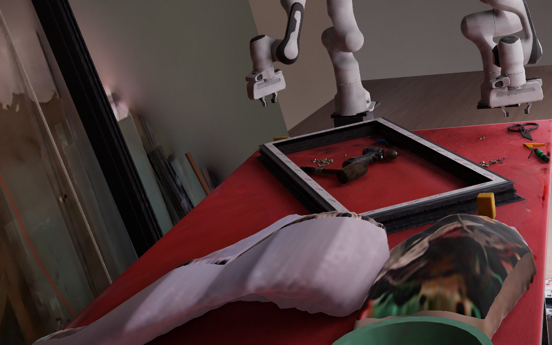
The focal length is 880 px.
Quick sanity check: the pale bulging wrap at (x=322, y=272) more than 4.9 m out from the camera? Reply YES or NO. NO.
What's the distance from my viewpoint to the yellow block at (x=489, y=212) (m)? Its depth is about 2.58 m.
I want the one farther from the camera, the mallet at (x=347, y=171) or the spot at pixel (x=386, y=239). The mallet at (x=347, y=171) lies farther out.
